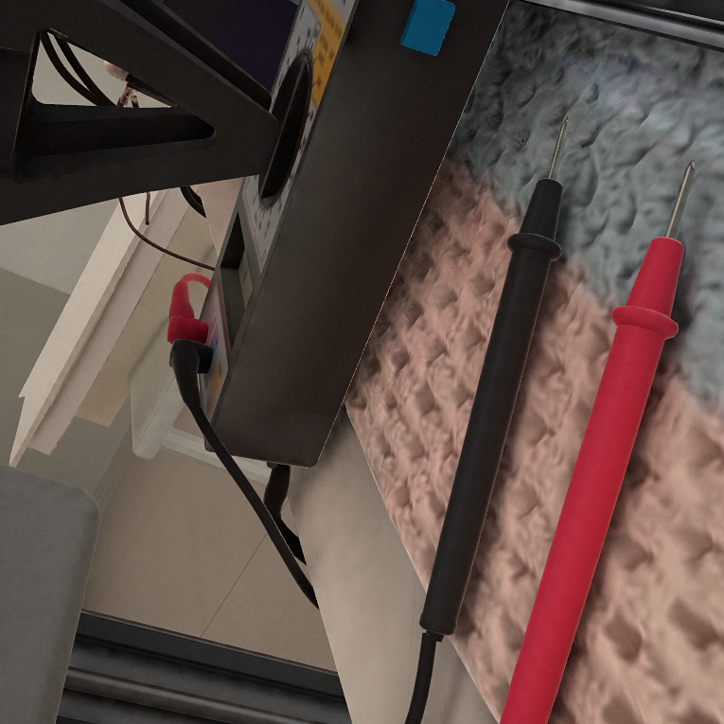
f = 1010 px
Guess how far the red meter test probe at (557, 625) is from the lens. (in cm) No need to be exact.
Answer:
The red meter test probe at (557, 625) sits about 17 centimeters away.
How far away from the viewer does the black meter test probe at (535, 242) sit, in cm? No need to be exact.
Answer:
21 centimeters from the camera.
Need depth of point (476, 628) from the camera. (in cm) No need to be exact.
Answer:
The camera is 20 centimeters from point (476, 628).
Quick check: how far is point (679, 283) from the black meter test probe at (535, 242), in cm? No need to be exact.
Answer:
About 4 centimeters, straight-line.
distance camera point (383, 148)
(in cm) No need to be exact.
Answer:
About 24 centimeters from the camera.
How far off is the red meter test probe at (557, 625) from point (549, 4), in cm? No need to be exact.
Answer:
I'd say 14 centimeters.
